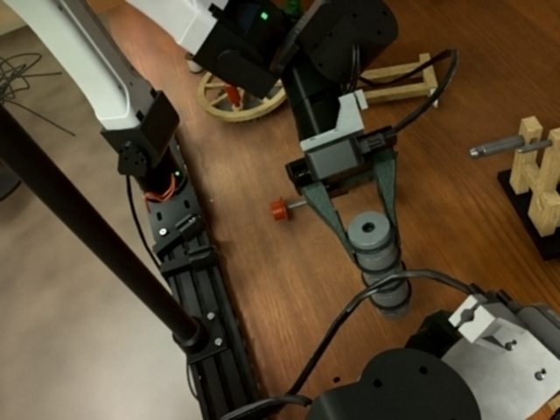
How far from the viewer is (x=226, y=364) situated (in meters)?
0.589

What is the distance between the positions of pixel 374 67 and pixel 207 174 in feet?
1.039

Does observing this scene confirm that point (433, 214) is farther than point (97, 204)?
No

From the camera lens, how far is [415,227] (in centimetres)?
66.6

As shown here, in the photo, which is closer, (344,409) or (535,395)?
(344,409)

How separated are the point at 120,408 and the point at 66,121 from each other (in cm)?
125.8

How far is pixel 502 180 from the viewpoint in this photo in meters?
0.665

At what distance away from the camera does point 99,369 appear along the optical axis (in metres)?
1.472

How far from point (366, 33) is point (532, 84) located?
0.435m

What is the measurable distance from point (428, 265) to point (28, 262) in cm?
150.8

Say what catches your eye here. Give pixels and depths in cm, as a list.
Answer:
- wheelset (278, 213): 69.2 cm
- wooden stand (535, 194): 59.2 cm

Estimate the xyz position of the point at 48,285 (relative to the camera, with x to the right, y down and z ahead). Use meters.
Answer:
(-0.720, 0.236, 1.687)

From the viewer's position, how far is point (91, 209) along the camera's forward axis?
16.40 inches

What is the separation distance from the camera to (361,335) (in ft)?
1.954

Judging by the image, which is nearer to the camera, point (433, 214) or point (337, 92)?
point (337, 92)

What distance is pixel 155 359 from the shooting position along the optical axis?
145.6 cm

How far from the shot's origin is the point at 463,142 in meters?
0.731

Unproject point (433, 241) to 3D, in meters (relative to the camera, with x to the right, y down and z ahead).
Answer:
(0.184, 0.037, 0.648)
